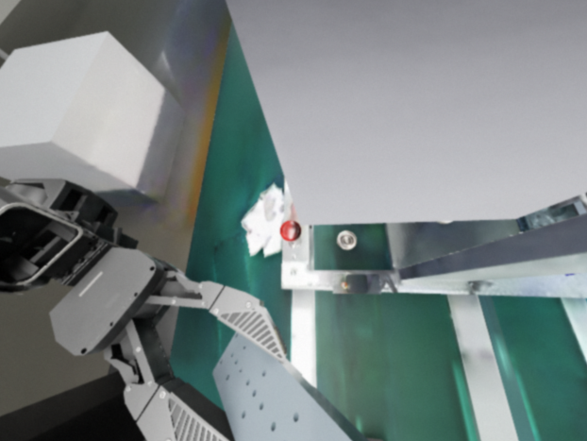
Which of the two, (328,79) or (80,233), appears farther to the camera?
(80,233)

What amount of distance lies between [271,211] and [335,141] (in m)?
0.34

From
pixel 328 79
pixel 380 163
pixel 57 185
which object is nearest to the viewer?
pixel 328 79

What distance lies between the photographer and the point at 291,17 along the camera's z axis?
1.20 inches

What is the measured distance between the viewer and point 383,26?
1.24 inches

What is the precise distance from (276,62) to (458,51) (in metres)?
0.03

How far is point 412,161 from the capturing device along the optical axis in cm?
6.4

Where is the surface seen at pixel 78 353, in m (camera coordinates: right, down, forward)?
(-0.158, 0.097, 0.147)

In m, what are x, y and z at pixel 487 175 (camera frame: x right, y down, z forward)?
(0.069, -0.016, 0.071)

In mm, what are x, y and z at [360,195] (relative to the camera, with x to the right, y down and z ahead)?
(29, -11, 88)

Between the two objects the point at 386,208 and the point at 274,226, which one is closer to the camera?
the point at 386,208

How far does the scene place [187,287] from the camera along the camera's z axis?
184mm

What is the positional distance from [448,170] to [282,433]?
0.16 m

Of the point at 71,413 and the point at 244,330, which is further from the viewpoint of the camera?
the point at 71,413

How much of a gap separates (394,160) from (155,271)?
7.78 inches

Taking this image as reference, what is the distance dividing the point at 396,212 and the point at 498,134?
5.6 cm

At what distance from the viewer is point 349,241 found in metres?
0.37

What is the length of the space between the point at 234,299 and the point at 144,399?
0.290 feet

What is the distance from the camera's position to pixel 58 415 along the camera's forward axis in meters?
0.42

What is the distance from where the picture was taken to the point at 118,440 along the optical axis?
1.611 ft

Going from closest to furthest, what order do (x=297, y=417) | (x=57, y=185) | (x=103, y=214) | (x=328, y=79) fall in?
(x=328, y=79), (x=297, y=417), (x=57, y=185), (x=103, y=214)

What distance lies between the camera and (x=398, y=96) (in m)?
0.04

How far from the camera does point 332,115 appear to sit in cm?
4.8
